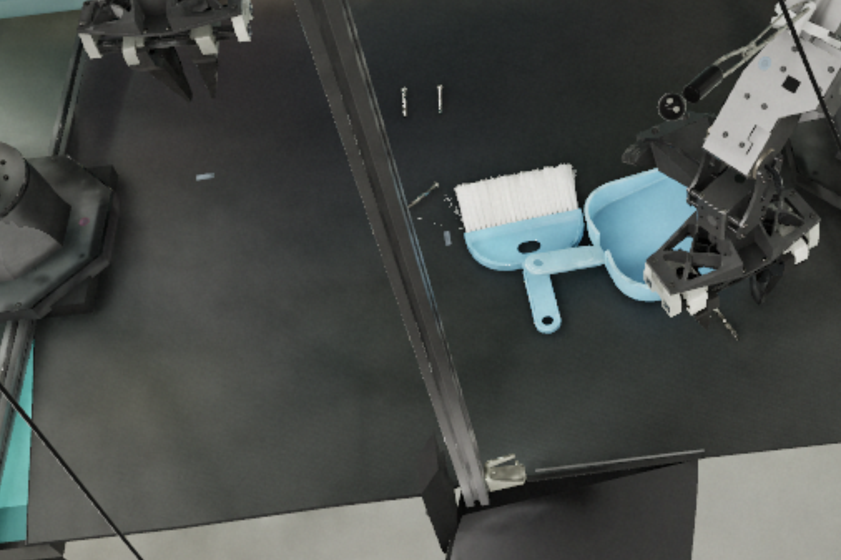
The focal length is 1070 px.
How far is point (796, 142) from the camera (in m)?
1.08
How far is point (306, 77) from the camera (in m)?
1.24
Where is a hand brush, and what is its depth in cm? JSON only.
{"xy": [539, 193], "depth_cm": 111.1}
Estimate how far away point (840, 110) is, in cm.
105.4
